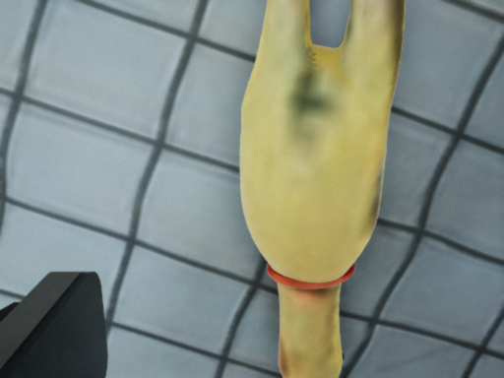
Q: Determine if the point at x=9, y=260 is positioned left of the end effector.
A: Yes
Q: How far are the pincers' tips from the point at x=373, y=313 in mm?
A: Around 96 millimeters
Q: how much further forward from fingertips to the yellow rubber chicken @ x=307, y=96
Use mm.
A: Around 46 millimeters
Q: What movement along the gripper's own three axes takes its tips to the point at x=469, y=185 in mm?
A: Right: 64 millimeters / up: 2 millimeters / forward: 79 millimeters
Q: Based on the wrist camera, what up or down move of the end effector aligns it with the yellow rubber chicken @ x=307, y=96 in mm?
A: Up: 35 millimeters
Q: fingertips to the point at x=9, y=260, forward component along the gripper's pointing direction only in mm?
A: Around 82 millimeters
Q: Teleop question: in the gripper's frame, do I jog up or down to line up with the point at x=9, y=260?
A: Down
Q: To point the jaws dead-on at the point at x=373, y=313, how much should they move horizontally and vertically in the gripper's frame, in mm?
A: Right: 34 millimeters / down: 46 millimeters
